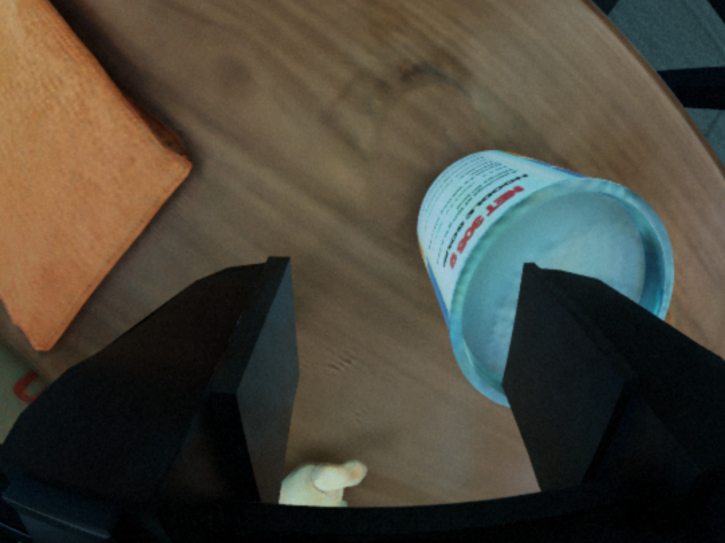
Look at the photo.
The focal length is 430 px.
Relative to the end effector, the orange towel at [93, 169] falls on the left.
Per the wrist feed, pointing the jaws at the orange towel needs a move up.
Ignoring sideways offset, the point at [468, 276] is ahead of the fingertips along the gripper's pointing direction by 2.6 centimetres.
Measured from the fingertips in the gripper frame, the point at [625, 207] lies 6.2 centimetres to the right, 1.2 centimetres up and 3.3 centimetres forward.
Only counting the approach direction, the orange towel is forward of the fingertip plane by 10.0 centimetres.
